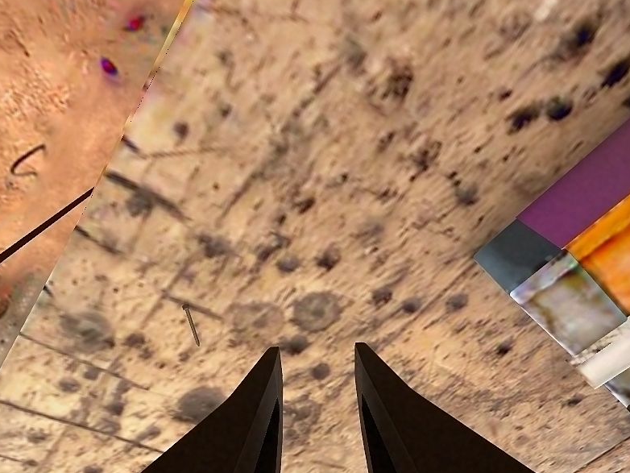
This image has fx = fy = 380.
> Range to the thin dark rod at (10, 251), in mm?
354 millimetres.
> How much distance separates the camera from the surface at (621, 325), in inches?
5.8 inches.
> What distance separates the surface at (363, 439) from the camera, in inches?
4.0 inches.
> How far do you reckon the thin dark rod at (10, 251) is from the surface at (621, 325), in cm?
45.3 centimetres.
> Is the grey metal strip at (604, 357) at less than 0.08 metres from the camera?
No.
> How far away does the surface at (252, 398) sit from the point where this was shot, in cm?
7.7 centimetres.
